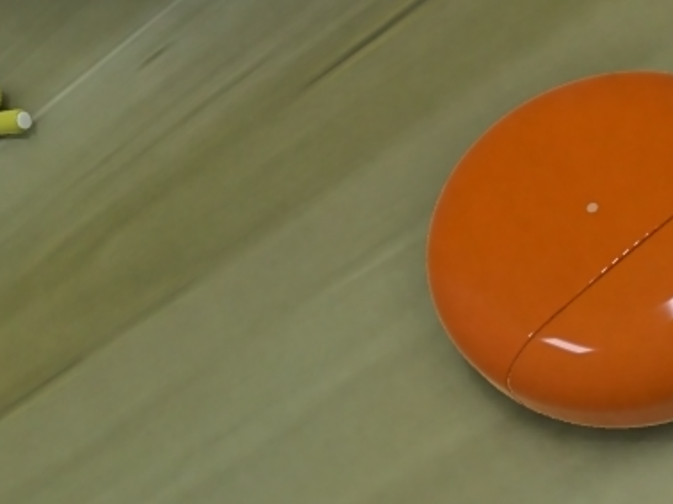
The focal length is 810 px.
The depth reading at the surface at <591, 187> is 10.4 centimetres.
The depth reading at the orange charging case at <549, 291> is 10.1 centimetres.
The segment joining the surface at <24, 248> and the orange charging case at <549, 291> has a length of 14.4 centimetres.
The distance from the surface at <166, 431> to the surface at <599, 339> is 8.6 centimetres.
